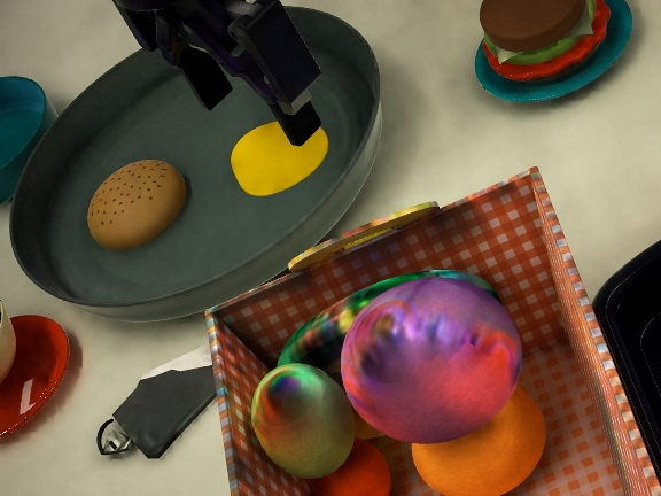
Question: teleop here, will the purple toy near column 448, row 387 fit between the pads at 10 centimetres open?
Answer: Yes

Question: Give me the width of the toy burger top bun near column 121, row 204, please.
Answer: 7 centimetres

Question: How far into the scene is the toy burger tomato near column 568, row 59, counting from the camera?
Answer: 108 centimetres

